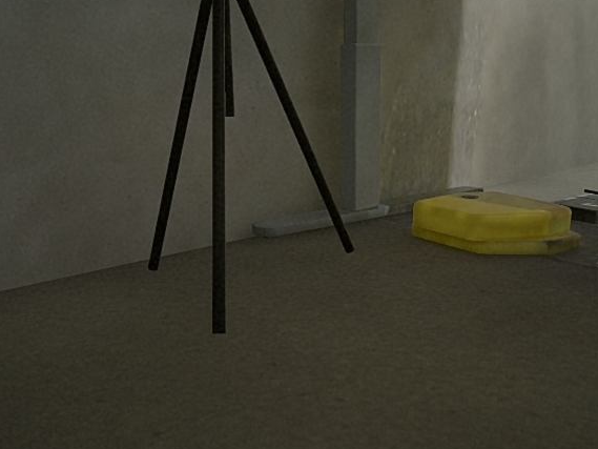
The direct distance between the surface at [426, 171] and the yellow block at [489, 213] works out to 0.49m.
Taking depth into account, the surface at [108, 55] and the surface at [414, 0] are 0.78m apart.
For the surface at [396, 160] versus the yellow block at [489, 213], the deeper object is the surface at [396, 160].
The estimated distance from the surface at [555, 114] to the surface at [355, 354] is 1.49m.
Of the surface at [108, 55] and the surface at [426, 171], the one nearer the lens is the surface at [108, 55].
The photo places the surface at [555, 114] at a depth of 1.91m.
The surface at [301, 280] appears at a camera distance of 0.98m.
